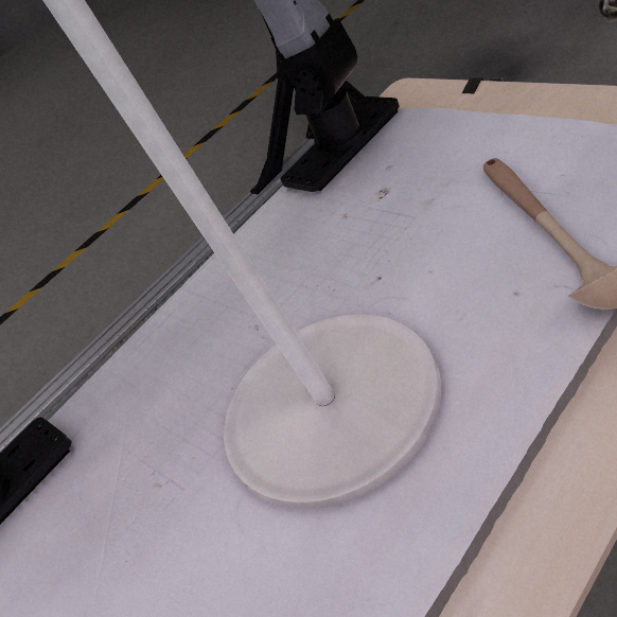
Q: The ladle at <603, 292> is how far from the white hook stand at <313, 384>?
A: 25.5 centimeters
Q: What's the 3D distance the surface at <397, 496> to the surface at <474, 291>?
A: 22.9 centimeters
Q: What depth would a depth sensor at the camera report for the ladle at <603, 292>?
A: 51.5 centimeters
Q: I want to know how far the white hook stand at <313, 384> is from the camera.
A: 57.3 centimeters
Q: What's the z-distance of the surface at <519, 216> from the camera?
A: 68.6 centimeters
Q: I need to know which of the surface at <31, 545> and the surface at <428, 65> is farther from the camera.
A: the surface at <428, 65>
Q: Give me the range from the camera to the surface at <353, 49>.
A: 84.1 centimeters
